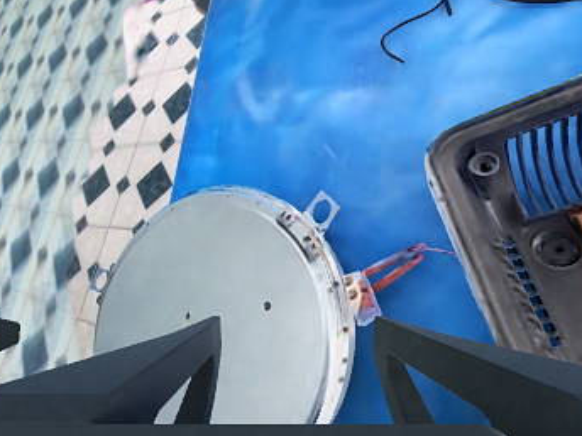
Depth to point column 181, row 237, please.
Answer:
230 millimetres
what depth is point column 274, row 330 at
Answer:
184 millimetres
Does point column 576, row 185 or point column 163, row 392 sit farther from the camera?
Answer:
point column 576, row 185
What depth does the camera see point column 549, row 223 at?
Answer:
171 millimetres
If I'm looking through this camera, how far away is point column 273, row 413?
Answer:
171 millimetres
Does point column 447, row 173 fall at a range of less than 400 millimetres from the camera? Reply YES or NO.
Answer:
YES
